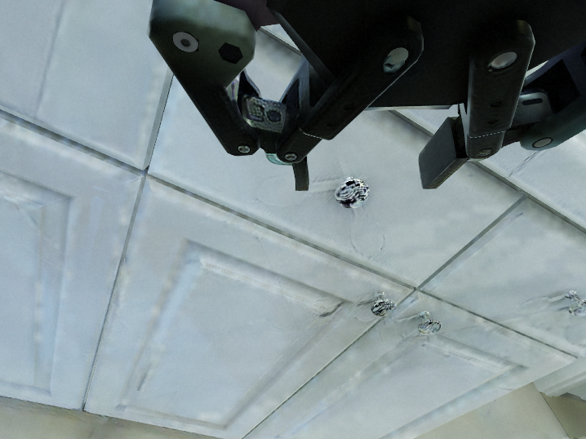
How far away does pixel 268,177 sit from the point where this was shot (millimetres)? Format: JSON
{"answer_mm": 276}
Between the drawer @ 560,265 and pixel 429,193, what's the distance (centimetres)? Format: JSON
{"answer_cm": 20.5}
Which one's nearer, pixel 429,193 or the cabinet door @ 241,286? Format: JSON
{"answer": "pixel 429,193"}
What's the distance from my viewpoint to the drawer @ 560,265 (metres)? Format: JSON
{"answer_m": 0.335}
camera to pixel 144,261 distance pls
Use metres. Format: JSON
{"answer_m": 0.346}
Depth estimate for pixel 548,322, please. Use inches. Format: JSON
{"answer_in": 15.7}
